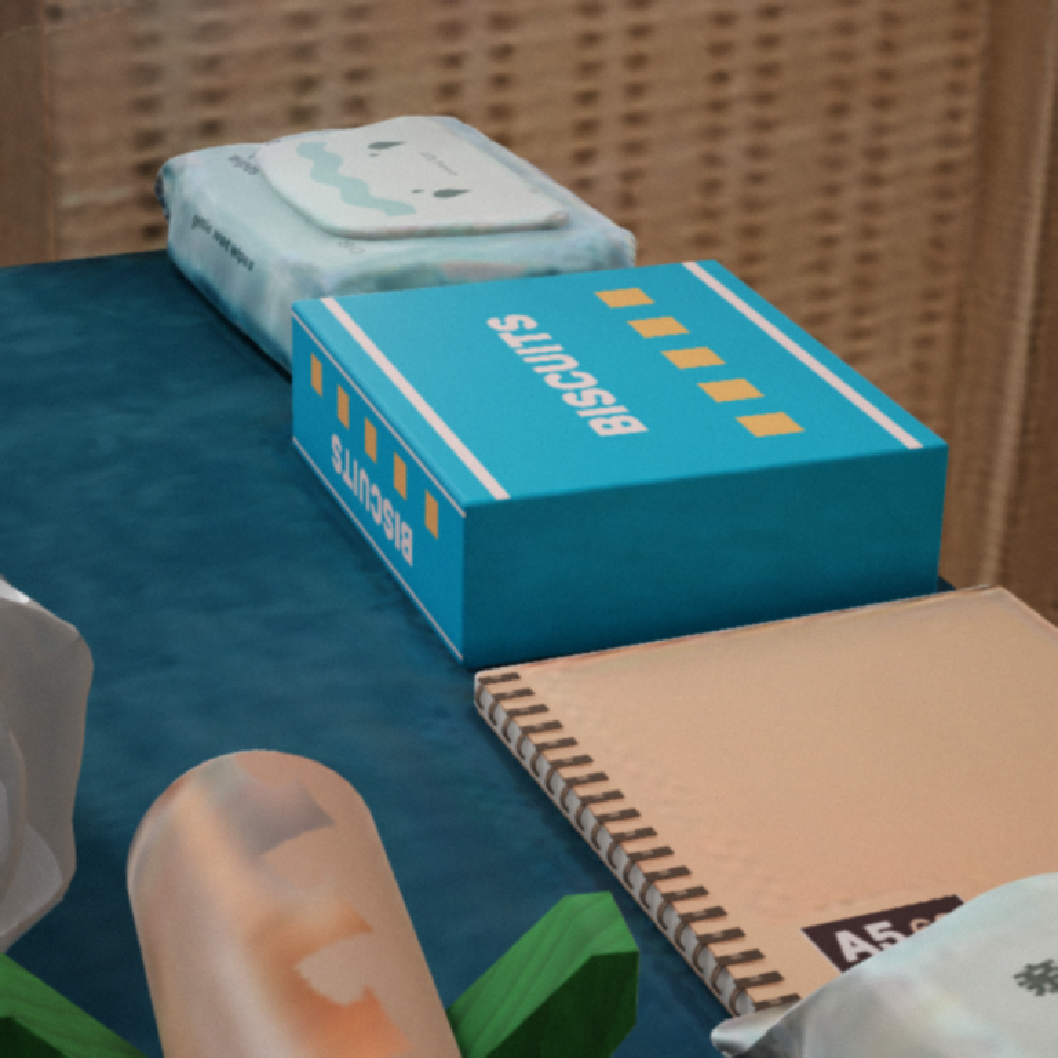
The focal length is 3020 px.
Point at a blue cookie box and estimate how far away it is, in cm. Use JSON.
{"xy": [580, 495], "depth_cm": 77.5}
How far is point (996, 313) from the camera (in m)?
1.362
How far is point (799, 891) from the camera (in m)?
0.665
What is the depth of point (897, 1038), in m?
0.518
